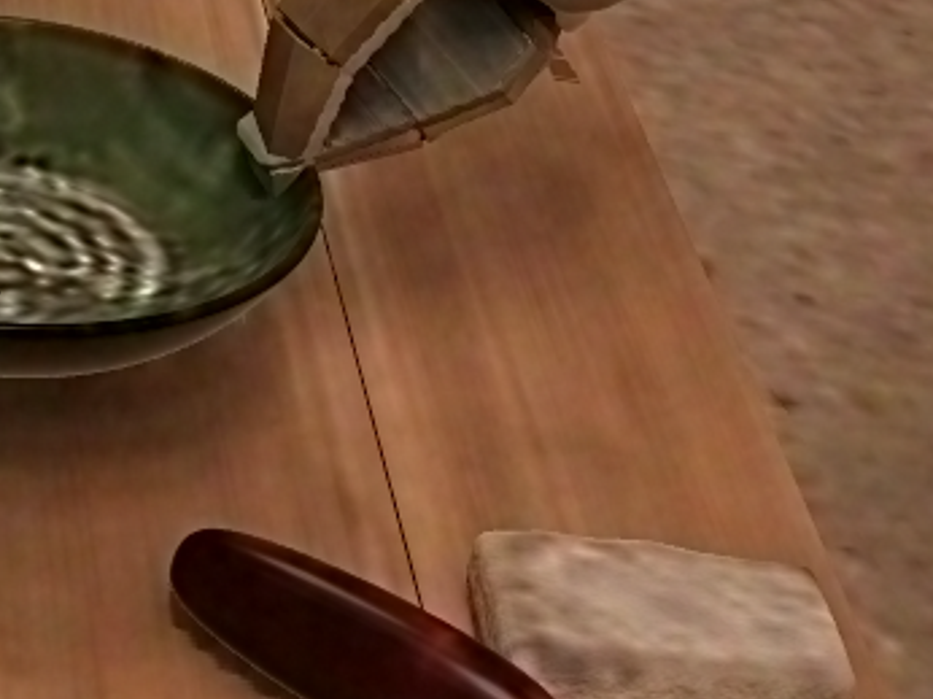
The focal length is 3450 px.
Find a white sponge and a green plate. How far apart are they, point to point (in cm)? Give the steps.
White sponge: pixel (562, 603), depth ~ 100.7 cm
Green plate: pixel (57, 236), depth ~ 109.6 cm
Offset across the image ~ 19.7 cm
Depth offset = 109.6 - 100.7 = 8.9 cm
Distance = sqrt(offset across the image**2 + depth offset**2) = sqrt(19.7**2 + 8.9**2) = 21.6 cm
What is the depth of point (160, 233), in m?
1.104
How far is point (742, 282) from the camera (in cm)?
224.9
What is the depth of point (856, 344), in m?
2.213
